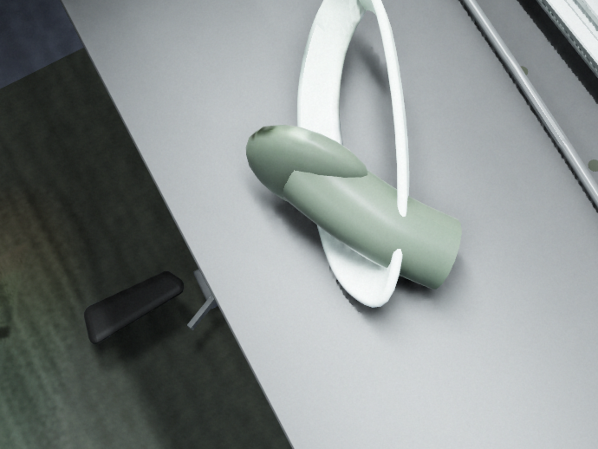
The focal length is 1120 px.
How far is the surface at 574,197 from the surface at 146,381, in centimeters? Format: JSON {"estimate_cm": 93.0}
i need the depth for the surface at 574,197
Give it in centimeters. Format: JSON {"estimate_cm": 42.1}
Which is further into the scene, the surface at 146,381 or the surface at 157,125? Format: JSON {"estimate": "surface at 146,381"}
Find the distance between the surface at 2,352 and the camera. Give it in centimeters. Format: JSON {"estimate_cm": 132.1}
quick q: the surface at 36,80 under 300 centimeters from the cam? Format: JSON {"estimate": true}
I want to know how far the surface at 334,260 is from the camera. Give it in centimeters. Format: JSON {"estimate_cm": 41.5}
Guess how far the surface at 369,280 is from the lens. Give it in centimeters. Format: JSON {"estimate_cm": 40.3}
Checking: how far is the surface at 36,80 from the surface at 369,280, in centimeters? Format: JSON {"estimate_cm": 113.7}
